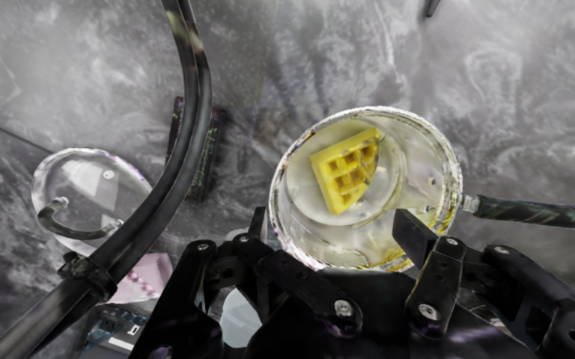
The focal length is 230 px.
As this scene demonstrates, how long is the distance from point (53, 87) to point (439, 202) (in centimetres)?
45.3

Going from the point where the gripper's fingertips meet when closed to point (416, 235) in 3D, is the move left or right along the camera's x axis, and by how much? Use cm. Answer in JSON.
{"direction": "right", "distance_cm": 4.3}

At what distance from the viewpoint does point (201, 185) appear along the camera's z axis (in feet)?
0.923

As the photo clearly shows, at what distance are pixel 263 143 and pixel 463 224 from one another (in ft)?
1.018

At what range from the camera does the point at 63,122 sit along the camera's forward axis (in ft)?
0.931

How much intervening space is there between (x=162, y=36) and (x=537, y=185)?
51.6 centimetres

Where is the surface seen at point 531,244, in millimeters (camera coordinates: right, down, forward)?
(369, 99, 344)

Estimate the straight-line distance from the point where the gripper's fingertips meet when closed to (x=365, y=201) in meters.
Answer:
0.168

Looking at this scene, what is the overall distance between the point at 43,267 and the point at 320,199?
44.3 cm

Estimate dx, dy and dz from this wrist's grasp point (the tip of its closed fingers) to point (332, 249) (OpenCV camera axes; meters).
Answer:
(0.025, 0.061, 0.106)

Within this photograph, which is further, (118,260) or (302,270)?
(302,270)

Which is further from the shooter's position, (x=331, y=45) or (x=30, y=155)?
(x=30, y=155)

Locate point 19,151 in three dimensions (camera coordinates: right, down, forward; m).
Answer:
(-0.349, -0.036, 0.295)

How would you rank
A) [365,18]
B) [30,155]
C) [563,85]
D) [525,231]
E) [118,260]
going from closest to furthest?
[118,260] → [365,18] → [563,85] → [30,155] → [525,231]

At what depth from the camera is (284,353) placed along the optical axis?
0.060 m

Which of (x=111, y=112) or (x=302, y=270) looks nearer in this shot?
(x=302, y=270)

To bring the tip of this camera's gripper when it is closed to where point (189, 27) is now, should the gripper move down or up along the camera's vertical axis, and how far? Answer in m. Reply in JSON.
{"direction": "up", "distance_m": 0.077}

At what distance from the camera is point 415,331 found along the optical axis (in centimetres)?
6.7

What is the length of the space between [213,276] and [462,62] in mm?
338

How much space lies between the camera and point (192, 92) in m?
0.083

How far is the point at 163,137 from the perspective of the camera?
0.290 metres

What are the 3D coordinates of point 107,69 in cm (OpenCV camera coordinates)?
(-21.0, -12.8, 26.5)

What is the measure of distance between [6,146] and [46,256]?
169mm

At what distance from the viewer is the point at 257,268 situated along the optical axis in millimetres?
92

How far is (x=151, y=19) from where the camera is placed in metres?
0.249

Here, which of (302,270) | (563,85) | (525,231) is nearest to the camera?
(302,270)

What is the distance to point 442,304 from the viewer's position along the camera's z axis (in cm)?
7.0
